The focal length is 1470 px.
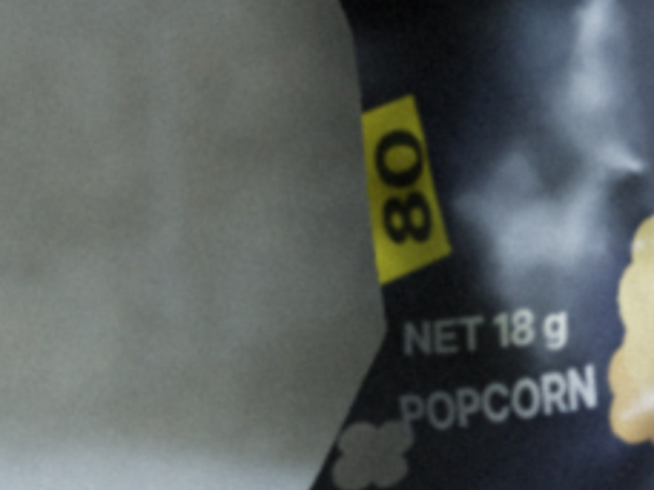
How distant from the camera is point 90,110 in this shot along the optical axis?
299 mm

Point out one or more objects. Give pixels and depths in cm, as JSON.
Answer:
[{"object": "popcorn bag", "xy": [543, 67], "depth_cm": 24.7}]

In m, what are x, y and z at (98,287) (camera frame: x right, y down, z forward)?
(-0.048, 0.009, 0.305)

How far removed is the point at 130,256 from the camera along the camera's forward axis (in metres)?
0.305

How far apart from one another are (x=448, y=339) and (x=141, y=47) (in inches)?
3.72

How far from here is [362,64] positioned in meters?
0.250

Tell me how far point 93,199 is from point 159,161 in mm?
16

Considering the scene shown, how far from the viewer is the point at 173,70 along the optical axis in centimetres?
30.2

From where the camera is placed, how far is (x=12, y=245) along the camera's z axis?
0.983ft

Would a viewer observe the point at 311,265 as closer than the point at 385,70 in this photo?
No

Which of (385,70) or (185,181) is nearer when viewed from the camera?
(385,70)

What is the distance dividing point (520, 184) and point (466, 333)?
0.087ft

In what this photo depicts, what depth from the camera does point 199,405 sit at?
31.3 centimetres

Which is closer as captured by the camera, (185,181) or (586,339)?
(586,339)

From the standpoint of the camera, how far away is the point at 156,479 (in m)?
0.313

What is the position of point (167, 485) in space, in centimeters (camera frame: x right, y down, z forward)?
(-3.4, 5.2, 31.4)

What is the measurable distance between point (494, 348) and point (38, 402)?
104 millimetres

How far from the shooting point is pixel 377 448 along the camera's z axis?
0.854 ft
